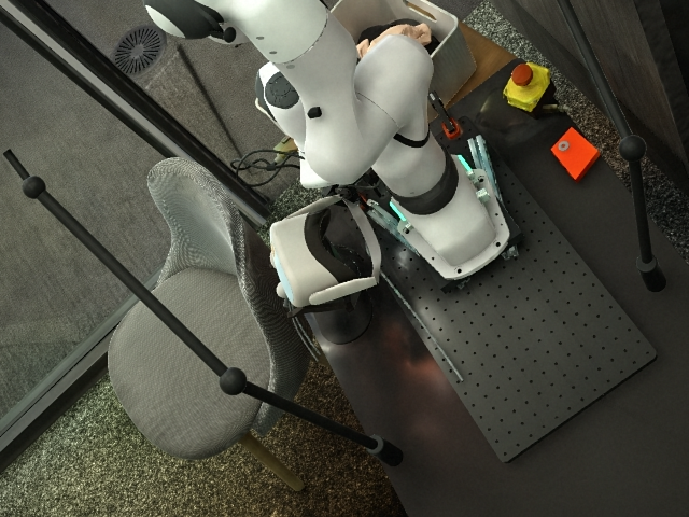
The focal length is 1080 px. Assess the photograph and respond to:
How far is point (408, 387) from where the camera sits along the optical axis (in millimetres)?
1887

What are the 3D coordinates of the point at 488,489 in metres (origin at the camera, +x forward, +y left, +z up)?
(1.755, -0.233, -0.374)

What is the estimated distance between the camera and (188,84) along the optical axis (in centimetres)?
358.0

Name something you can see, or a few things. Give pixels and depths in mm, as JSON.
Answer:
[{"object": "headset", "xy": [305, 231], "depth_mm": 1855}, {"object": "orange block", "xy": [579, 147], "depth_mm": 1914}, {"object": "emergency stop button", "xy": [536, 88], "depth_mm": 1929}, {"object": "clamp", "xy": [434, 98], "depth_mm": 2053}]

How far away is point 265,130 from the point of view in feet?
11.013

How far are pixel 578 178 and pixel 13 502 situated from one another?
6.926ft

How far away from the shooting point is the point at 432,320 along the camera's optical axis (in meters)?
1.905

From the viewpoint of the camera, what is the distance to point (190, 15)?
1466 millimetres

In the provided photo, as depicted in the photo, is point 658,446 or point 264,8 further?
point 658,446

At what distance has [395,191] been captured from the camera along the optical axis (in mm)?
1804

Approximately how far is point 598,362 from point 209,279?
1.118 meters

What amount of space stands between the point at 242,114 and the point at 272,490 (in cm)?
121.3

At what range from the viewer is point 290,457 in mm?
2877

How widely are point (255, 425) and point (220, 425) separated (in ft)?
0.259

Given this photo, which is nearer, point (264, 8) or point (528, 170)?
point (264, 8)

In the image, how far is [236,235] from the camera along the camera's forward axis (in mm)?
2153

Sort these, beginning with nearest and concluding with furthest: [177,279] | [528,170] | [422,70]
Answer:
[422,70] → [528,170] → [177,279]

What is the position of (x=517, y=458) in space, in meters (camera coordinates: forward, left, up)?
(1.755, -0.280, -0.324)
